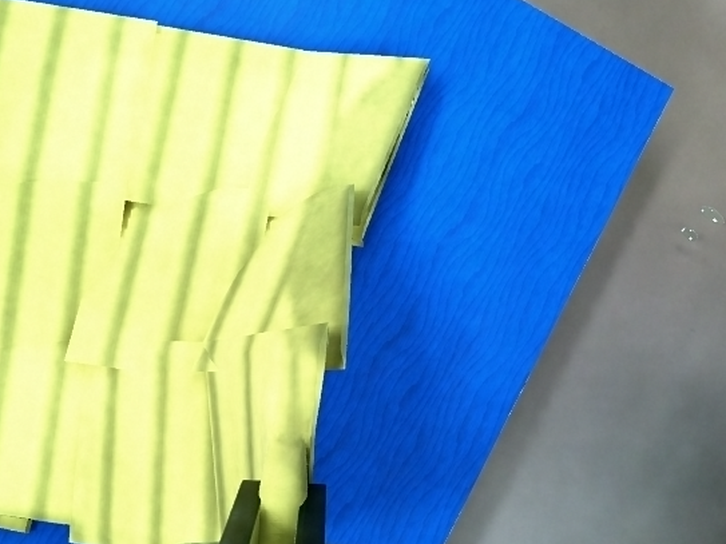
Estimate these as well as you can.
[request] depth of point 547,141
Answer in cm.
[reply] 28.3
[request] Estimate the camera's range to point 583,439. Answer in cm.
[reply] 37.9
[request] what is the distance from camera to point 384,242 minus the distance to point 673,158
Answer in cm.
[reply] -13.2
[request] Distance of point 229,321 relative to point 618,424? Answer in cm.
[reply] 29.9
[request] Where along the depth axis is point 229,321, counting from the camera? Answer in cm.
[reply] 20.9
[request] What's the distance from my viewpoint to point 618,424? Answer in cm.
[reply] 38.3
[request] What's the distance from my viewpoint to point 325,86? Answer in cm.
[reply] 25.0
